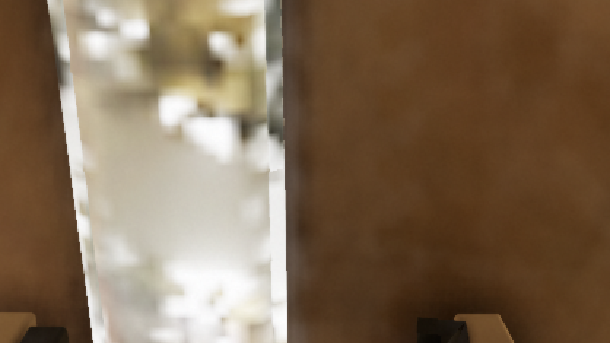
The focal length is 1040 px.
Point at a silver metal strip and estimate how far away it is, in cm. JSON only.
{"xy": [209, 171], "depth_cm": 8.4}
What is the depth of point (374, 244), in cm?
9.2
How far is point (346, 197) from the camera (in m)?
0.090
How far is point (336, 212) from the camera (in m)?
0.090
